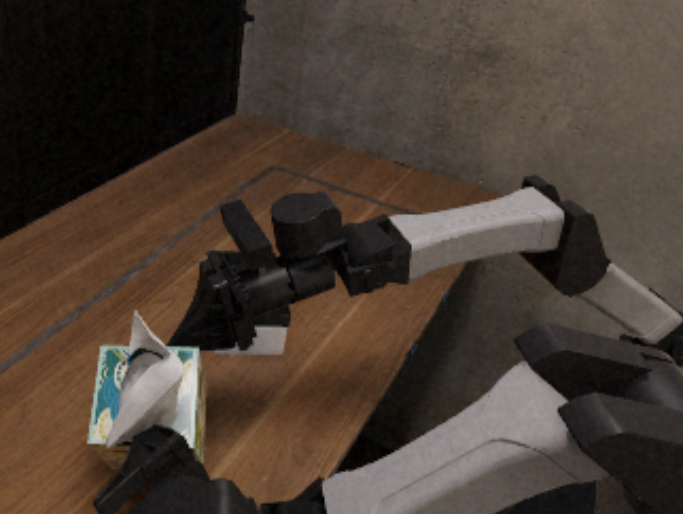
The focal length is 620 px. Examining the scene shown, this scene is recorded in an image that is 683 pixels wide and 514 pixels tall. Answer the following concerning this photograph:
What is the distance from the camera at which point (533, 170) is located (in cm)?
153.8

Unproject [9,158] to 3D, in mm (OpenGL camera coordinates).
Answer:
(-605, 181, -1014)

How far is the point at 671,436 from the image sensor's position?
0.414 metres

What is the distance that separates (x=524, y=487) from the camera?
1.487ft

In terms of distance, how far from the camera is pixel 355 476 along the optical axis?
49.1 cm

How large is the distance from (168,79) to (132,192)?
0.986 feet

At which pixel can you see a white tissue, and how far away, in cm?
(164,393), 59.3 cm

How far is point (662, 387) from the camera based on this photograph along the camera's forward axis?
469 mm

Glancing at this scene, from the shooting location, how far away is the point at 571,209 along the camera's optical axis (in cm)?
78.1

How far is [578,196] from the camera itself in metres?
1.529

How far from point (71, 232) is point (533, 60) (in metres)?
1.018

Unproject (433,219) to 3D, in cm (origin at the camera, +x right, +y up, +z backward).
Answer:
(9.0, 4.5, -76.7)

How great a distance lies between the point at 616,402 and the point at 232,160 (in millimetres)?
1213

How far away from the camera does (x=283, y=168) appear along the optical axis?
151.6 centimetres
